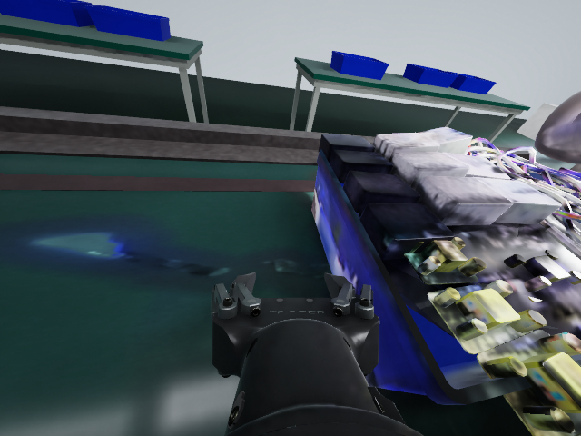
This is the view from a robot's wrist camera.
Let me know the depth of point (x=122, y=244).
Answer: I'd estimate 24.9 centimetres.
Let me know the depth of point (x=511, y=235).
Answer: I'd estimate 19.7 centimetres.
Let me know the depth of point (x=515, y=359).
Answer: I'd estimate 10.7 centimetres.
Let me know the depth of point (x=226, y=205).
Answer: I'd estimate 32.6 centimetres.
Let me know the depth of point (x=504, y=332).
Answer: I'd estimate 13.4 centimetres.
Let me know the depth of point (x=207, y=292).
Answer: I'd estimate 22.4 centimetres.
